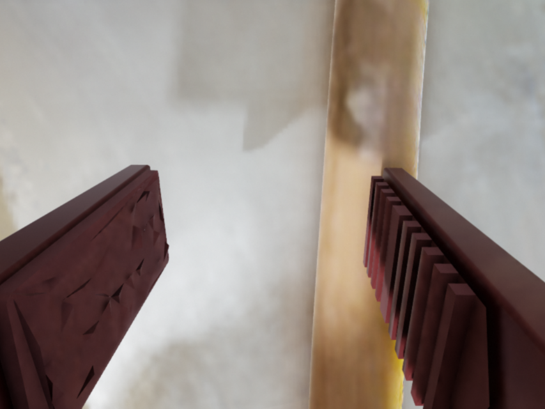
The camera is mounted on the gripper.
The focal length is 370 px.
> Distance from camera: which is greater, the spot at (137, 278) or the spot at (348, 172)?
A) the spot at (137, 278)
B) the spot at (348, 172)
B)
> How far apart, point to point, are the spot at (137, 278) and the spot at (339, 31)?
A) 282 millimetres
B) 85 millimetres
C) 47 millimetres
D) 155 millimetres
B)
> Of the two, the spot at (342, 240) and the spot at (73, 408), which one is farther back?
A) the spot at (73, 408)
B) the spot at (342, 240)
B)
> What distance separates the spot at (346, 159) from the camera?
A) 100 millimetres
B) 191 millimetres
A)
